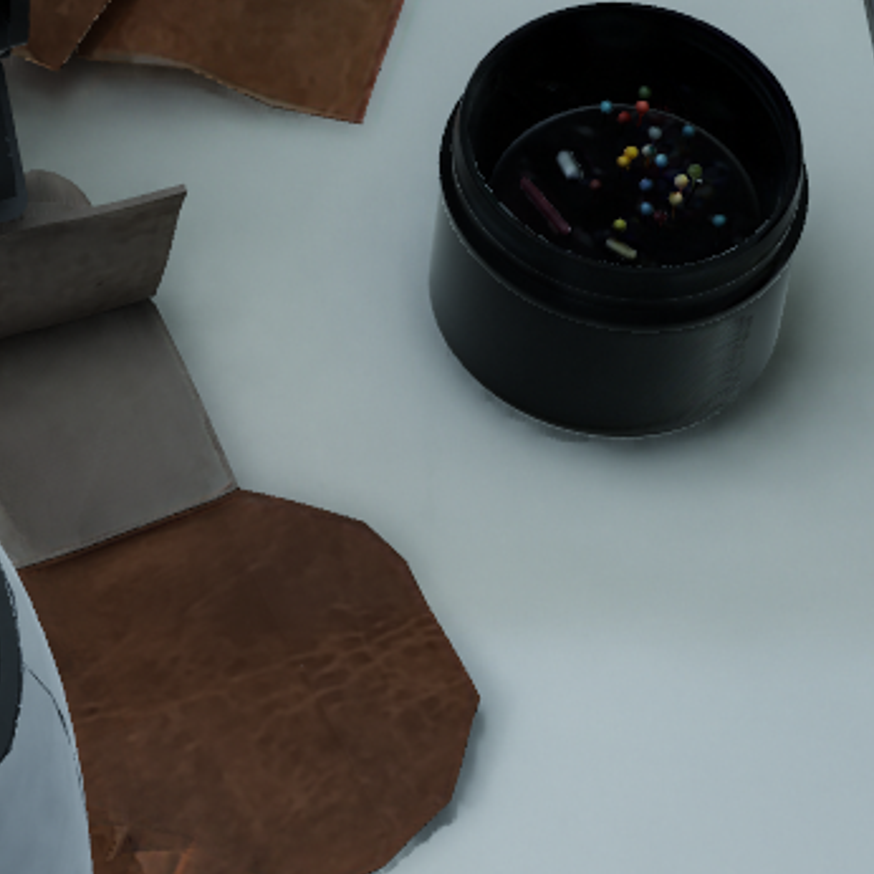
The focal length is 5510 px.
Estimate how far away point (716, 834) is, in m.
1.297
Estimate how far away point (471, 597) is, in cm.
133.1
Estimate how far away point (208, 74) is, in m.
1.411
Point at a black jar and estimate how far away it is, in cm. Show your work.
Location: (647, 367)
Opposite edges: (562, 429), (665, 7)
Apparent span = √((665 − 562)² + (429 − 7)²) = 434 px
True span ≈ 10.7 cm
Depth = focal length × true span / apparent span = 5510 × 10.7 / 434 = 135.8 cm
